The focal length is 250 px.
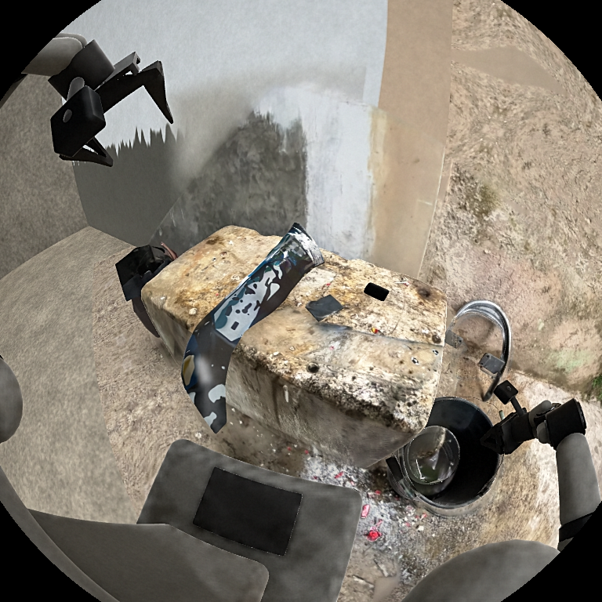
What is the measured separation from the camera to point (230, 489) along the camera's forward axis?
1.315ft

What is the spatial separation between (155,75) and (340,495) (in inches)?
27.81

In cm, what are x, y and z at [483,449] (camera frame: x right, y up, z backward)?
(48.9, -39.9, -45.7)

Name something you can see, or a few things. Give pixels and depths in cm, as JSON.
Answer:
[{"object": "curved grey metal band", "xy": [485, 362], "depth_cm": 71.2}, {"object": "curved camouflage shell", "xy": [213, 341], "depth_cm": 39.6}, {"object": "dark blue-grey flat plate", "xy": [330, 307], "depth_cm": 53.7}]

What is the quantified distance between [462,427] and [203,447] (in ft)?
2.28

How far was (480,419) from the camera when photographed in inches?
19.41

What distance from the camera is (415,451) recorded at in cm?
56.4

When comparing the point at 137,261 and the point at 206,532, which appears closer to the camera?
the point at 206,532

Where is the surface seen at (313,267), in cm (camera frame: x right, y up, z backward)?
(3.4, 8.6, -64.0)

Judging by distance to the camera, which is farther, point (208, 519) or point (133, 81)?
point (208, 519)

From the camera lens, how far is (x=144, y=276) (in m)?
0.88

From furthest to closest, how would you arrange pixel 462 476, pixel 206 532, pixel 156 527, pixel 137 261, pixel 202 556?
pixel 137 261, pixel 462 476, pixel 206 532, pixel 156 527, pixel 202 556

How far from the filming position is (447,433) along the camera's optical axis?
1.850 ft

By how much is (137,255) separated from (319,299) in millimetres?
947

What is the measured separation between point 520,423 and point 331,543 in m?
0.43

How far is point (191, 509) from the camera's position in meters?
0.36

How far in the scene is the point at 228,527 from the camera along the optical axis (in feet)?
1.10

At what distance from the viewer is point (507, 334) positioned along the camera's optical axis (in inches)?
26.69
